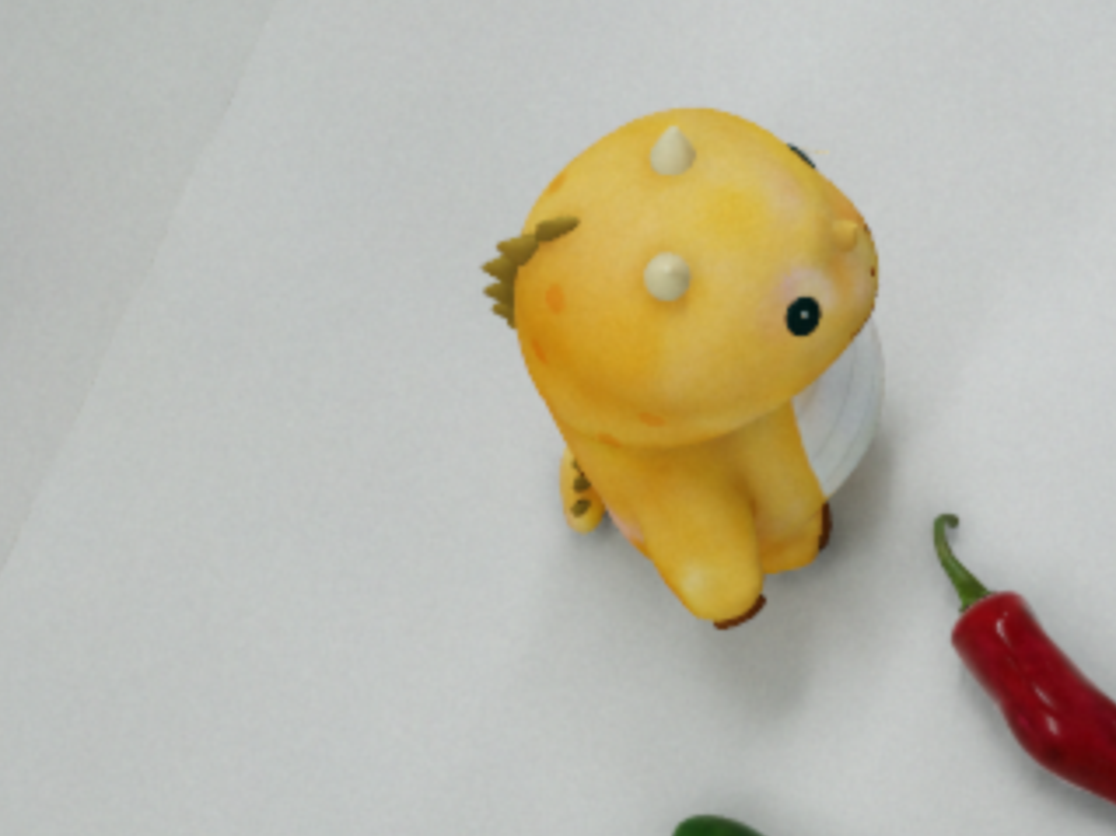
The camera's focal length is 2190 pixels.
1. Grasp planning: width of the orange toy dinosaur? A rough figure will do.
5 inches
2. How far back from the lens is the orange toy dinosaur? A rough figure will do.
30 inches
